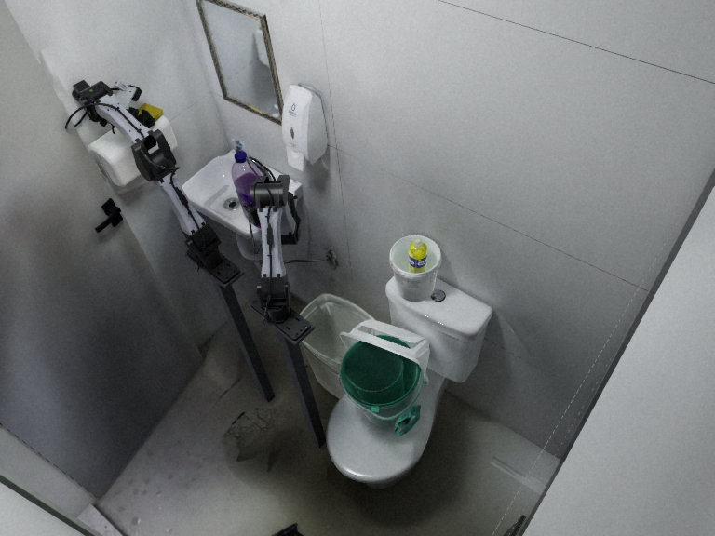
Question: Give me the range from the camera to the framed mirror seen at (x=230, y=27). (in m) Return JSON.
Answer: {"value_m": 1.87}

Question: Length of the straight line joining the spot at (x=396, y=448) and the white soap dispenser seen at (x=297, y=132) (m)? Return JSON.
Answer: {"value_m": 1.12}

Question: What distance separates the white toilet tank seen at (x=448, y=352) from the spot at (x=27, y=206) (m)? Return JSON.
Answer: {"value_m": 1.39}

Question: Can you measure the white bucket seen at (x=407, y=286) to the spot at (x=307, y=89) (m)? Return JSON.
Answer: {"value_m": 0.69}

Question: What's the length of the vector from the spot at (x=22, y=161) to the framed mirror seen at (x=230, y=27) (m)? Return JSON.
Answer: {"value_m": 0.73}

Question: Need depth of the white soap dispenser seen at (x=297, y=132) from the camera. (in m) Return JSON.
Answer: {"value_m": 1.85}

